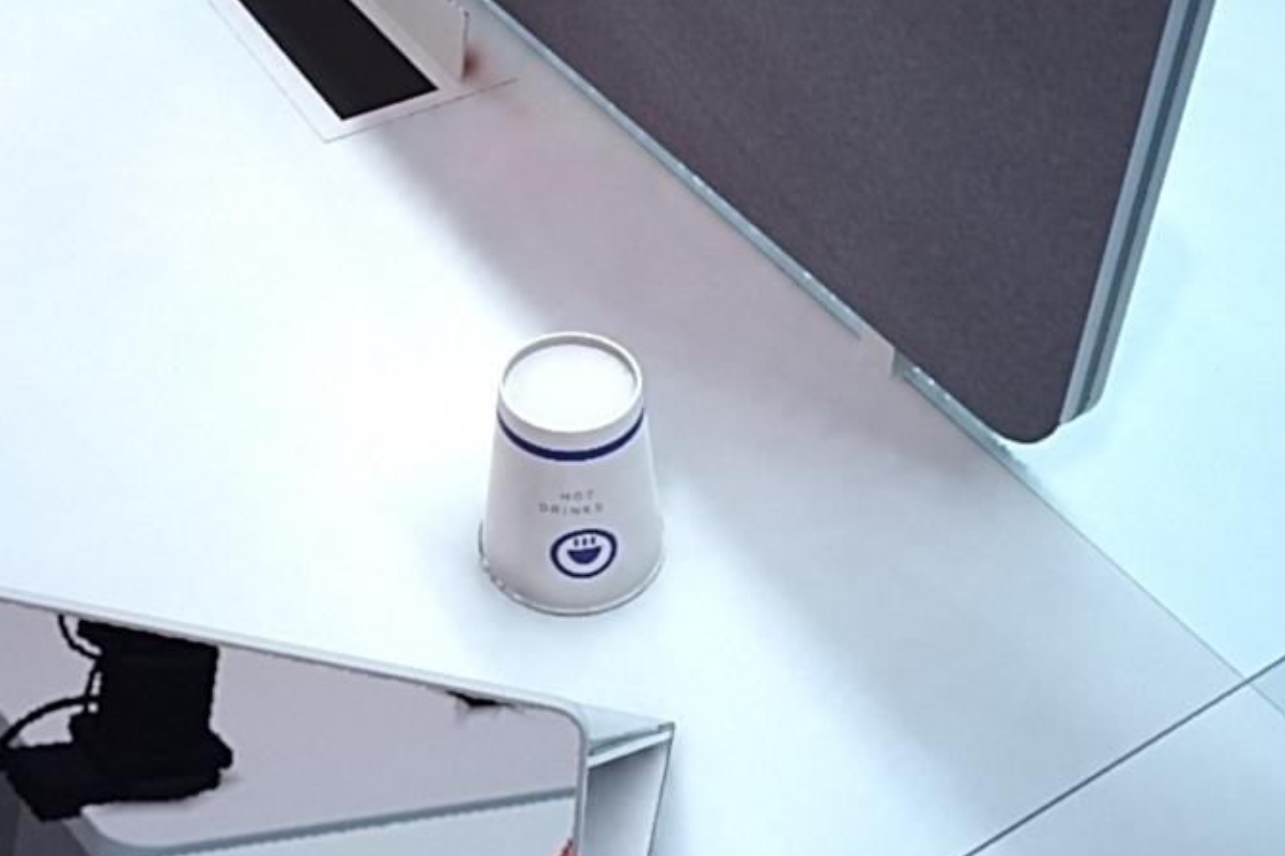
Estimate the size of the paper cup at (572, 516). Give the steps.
True size ≈ 10.9 cm
Edges: (572, 333), (572, 616)
Size in the image = 616 − 333 = 283 px
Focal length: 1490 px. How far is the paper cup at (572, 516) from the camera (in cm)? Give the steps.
Depth = focal length × true size / size in the image = 1490 × 10.9 / 283 = 57.4 cm
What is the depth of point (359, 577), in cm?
59.6
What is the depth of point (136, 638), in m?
0.318
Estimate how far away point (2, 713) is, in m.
0.334
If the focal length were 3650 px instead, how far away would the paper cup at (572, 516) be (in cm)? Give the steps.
Depth = focal length × true size / size in the image = 3650 × 10.9 / 283 = 140.6 cm
